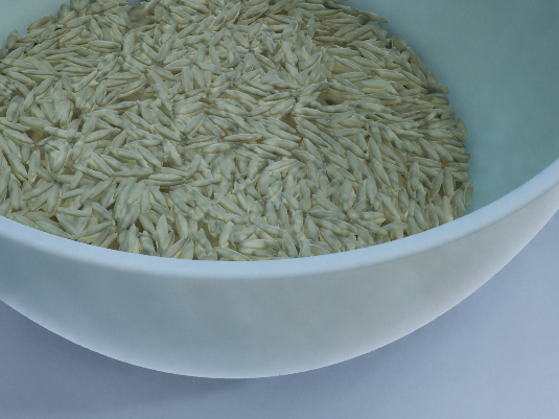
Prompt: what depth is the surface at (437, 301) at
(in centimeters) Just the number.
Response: 18.0

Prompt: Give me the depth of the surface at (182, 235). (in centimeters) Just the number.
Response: 22.0

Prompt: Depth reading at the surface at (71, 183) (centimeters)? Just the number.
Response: 22.8

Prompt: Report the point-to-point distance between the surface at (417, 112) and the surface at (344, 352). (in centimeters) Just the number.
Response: 8.3

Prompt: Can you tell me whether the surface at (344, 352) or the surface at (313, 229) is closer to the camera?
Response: surface at (344, 352)

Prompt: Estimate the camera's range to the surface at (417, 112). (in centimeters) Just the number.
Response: 25.5

